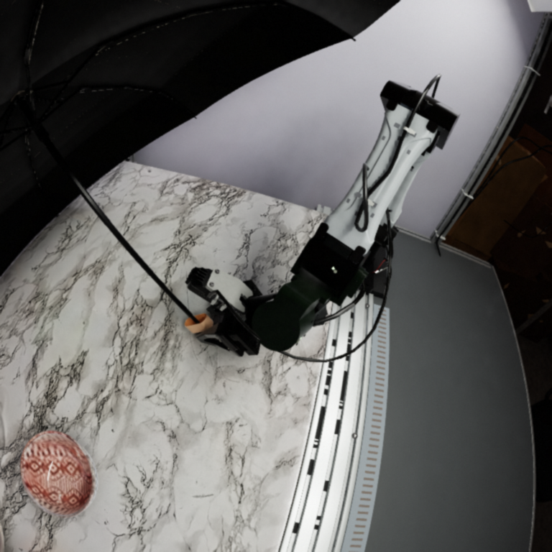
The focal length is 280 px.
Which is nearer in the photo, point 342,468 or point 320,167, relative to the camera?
point 342,468

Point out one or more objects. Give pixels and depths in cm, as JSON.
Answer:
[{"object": "patterned bowl", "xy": [44, 478], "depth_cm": 23.0}]

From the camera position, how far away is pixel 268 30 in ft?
1.08

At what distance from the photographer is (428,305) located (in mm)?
612

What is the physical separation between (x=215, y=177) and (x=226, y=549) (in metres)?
0.91

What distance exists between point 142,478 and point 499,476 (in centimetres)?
65.2

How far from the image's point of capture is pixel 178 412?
14.61 inches

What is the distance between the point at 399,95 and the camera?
0.26 metres

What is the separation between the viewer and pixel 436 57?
442mm

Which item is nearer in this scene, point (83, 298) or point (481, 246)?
point (83, 298)

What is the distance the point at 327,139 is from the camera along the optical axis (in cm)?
67.9

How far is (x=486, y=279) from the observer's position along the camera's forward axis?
729mm

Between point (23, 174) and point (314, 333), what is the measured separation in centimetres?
66.3

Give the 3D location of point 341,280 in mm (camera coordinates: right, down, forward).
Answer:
(79, 6, 339)

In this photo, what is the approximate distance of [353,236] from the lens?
32.1cm

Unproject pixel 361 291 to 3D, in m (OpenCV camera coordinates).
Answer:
(0.107, 0.019, 0.343)

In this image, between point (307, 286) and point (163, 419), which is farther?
point (163, 419)

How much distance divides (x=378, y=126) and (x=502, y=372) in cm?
68.7
